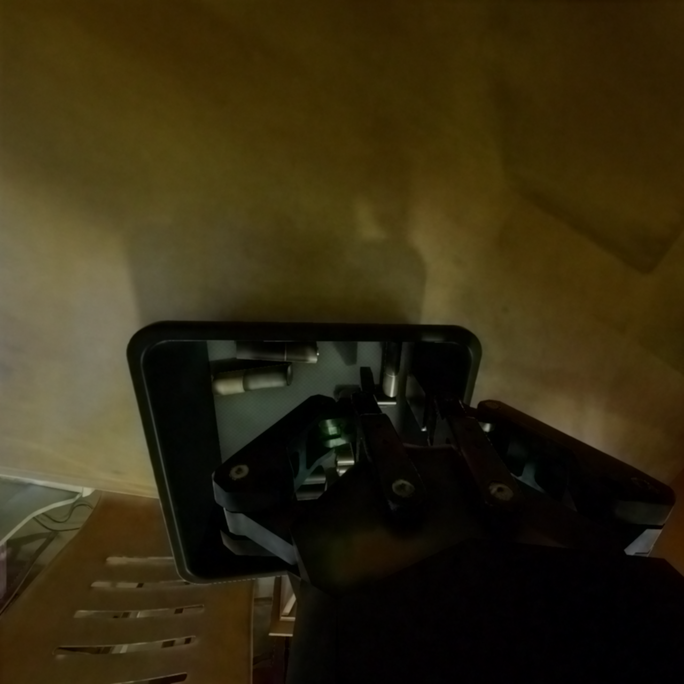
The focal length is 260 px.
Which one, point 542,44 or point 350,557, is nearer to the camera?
point 350,557

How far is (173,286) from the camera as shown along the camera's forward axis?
155 mm

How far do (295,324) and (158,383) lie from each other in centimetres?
7.4

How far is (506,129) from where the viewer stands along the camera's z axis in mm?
150

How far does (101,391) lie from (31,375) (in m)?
0.038

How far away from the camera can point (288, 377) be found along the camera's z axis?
0.168 meters

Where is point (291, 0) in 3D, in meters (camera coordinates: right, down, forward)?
(-0.024, -0.161, 0.121)

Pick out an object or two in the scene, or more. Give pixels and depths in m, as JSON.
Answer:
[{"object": "dining chair", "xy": [12, 590], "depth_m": 0.959}, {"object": "large battery", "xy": [224, 381], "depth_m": 0.162}, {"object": "cylinder", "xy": [389, 376], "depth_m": 0.179}]

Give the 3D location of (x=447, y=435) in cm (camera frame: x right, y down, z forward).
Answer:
(4.0, 3.5, 9.7)

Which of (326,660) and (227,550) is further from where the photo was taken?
(227,550)

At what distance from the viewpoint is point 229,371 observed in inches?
6.60

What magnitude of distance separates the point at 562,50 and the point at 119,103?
234 mm

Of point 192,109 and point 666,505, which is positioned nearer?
point 666,505

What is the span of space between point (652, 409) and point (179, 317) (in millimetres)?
406

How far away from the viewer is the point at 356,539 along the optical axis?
0.060m

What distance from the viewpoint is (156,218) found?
5.60 inches

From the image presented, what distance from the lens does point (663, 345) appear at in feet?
0.715

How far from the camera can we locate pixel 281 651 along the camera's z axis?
3.374 feet
